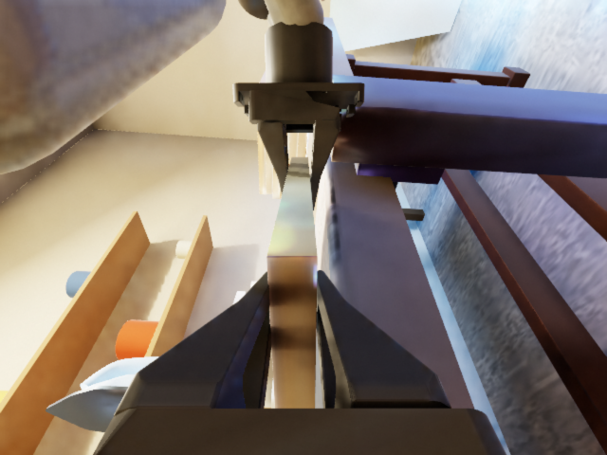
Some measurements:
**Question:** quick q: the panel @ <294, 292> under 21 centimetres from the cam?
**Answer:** Yes

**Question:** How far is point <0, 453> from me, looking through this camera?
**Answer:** 92.1 centimetres

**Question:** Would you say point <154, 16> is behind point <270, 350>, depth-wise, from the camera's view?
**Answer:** No

